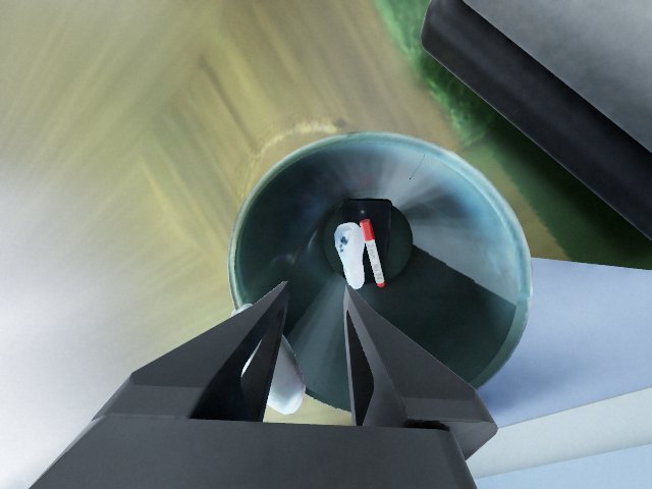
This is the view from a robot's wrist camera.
I'd like the distance from the camera to the spot at (482, 65). Measure in millimetres. Use a full sentence. The distance between the lens and the spot at (482, 65) is 233 millimeters.
I'd like the distance from the camera to the white game controller near (345, 243). Measure in millimetres. Use a full sentence. The distance between the lens and the white game controller near (345, 243) is 317 millimeters.
I'd like the distance from the camera to the spot at (618, 17). Measure in millimetres. Use a full sentence. The distance between the lens and the spot at (618, 17) is 145 millimeters.
I'd like the distance from the camera to the black phone near (351, 210). Measure in millimetres. Use a full sentence. The distance between the lens and the black phone near (351, 210) is 344 millimeters.
